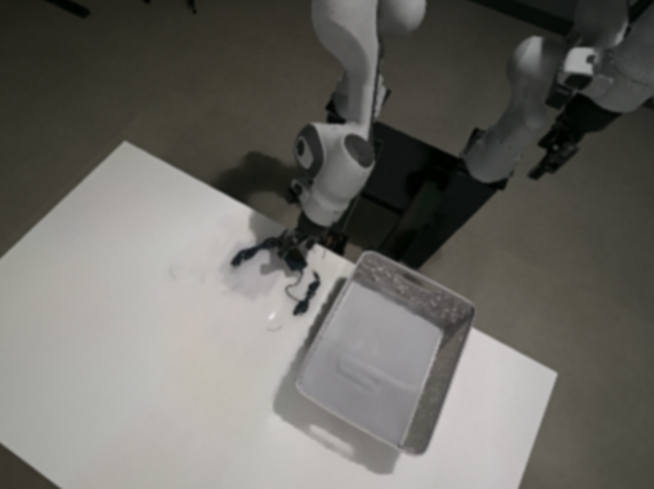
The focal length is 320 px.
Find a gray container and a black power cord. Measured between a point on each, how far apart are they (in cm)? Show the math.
Gray container: at (386, 350), depth ≈ 80.0 cm
Black power cord: at (300, 265), depth ≈ 83.0 cm
Gap across the image ≈ 29.8 cm
Depth gap = 83.0 - 80.0 = 3.0 cm
Total distance = √(gap across the image² + depth gap²) = √(29.8² + 3.0²) = 30.0 cm
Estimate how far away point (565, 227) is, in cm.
187.7
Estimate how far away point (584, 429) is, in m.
1.473
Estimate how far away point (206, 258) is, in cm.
86.8
